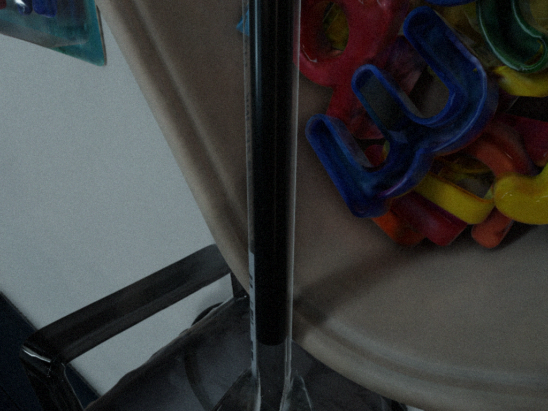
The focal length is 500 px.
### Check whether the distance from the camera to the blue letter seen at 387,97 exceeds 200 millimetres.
no

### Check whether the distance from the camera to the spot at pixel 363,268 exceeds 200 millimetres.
no

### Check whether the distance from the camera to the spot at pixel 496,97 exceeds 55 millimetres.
yes

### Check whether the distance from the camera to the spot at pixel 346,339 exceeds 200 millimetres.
no

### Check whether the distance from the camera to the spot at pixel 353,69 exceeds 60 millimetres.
yes

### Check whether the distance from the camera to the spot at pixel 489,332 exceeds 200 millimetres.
no

